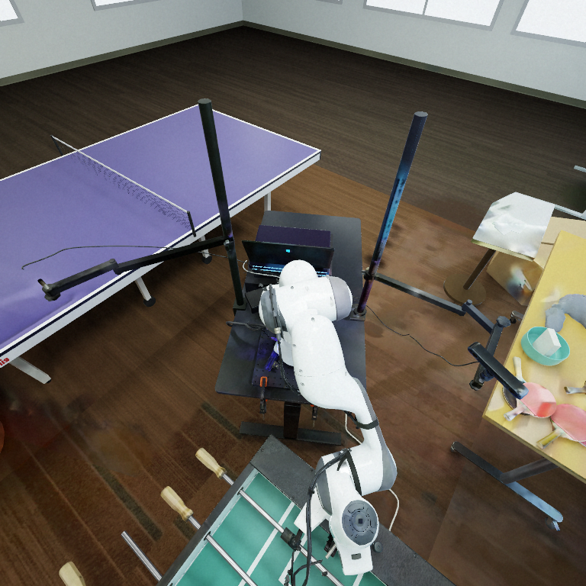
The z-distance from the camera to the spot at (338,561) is 102 centimetres.
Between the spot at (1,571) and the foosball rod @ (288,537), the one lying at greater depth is the spot at (1,571).
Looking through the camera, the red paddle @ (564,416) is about 128 centimetres away.
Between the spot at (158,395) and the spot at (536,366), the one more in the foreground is the spot at (536,366).
